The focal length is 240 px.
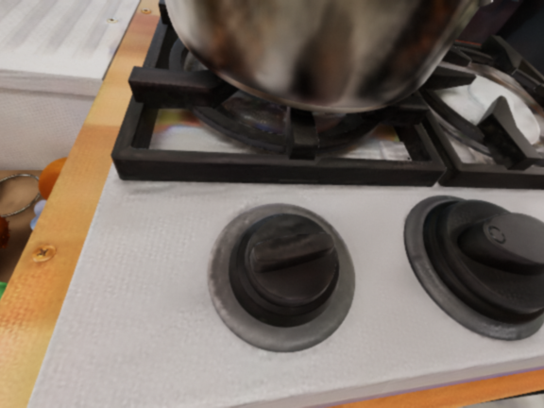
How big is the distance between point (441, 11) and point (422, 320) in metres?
0.092

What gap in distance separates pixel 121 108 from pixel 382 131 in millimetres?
142

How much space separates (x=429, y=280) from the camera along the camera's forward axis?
0.083m

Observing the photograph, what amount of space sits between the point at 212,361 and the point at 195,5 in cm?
10.0

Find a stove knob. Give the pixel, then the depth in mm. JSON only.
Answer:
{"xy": [489, 237], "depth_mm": 71}

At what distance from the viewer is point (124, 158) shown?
0.085 metres

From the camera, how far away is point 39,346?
3.01 inches

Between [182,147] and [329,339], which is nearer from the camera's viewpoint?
[329,339]

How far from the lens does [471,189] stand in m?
0.115

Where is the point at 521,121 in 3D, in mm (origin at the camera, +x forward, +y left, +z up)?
(142, -159, 52)

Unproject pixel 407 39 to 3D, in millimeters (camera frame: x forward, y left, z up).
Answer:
(63, -37, 45)

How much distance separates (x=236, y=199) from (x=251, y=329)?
46 mm

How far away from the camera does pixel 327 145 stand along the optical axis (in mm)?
101

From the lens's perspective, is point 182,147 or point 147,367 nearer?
point 147,367

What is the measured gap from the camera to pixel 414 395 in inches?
3.16

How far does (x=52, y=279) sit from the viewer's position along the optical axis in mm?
86

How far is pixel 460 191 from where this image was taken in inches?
4.45
